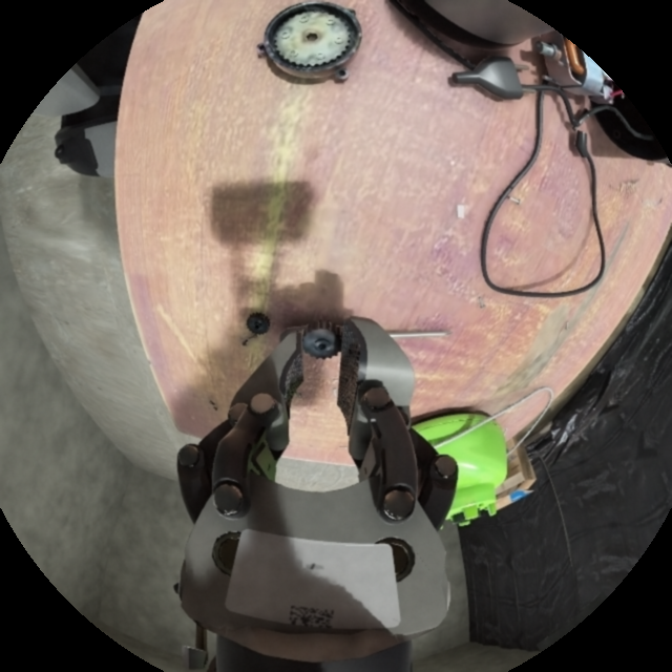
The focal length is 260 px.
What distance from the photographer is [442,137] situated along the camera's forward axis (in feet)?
0.414

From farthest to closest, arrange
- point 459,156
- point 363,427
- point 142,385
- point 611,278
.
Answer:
point 142,385, point 611,278, point 459,156, point 363,427

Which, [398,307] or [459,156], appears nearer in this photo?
[459,156]

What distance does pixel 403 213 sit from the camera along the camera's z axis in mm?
164

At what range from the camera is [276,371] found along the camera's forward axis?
0.100 metres

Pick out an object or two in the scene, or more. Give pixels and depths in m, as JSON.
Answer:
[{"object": "dark grey power plug", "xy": [468, 77], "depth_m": 0.087}, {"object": "black gearbox", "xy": [330, 48], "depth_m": 0.081}]

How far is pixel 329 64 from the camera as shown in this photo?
0.087 meters

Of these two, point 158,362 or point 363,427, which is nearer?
point 363,427

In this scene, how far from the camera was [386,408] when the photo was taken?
7.6 centimetres

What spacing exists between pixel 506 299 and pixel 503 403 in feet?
0.634

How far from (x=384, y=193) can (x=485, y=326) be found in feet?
0.526

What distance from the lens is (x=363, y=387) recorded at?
0.086 metres

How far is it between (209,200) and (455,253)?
0.623 ft

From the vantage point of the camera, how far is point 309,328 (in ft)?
0.405

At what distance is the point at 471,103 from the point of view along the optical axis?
10.6 cm

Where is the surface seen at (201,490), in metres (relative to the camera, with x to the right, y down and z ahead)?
(-0.041, 0.047, 0.062)

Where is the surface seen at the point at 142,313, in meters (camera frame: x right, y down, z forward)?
(-0.202, -0.024, 0.218)

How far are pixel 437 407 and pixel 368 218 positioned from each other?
0.254 metres
